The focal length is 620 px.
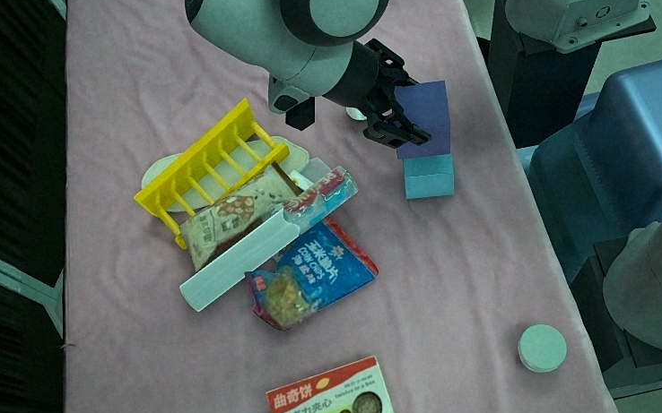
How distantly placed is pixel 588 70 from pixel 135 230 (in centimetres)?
81.5

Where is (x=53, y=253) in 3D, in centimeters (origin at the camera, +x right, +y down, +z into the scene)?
(-77.0, 13.2, 172.4)

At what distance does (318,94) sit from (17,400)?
0.960 m

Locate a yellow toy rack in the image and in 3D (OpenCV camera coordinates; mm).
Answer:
(171, 178), at (-235, -41, 917)

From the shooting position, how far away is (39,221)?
1.642m

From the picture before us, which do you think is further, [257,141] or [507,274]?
[257,141]

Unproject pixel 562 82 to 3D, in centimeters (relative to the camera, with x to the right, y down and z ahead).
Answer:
(41.4, -22.1, 111.0)

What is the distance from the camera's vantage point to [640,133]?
2.929 ft

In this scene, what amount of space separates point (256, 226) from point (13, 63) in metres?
0.884

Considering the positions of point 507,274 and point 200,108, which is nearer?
point 507,274

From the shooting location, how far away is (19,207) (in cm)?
156.0

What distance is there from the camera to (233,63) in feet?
3.575

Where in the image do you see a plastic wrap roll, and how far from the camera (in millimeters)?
(326, 187), 886 millimeters

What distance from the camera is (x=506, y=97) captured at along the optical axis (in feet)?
3.788

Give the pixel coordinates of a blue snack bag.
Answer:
(315, 269)

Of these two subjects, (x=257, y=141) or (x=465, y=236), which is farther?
(x=257, y=141)

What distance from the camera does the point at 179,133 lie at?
1.044 m

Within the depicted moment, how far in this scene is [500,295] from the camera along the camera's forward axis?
33.44 inches

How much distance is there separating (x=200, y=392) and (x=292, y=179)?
33.7cm

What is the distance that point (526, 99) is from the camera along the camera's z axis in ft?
3.751
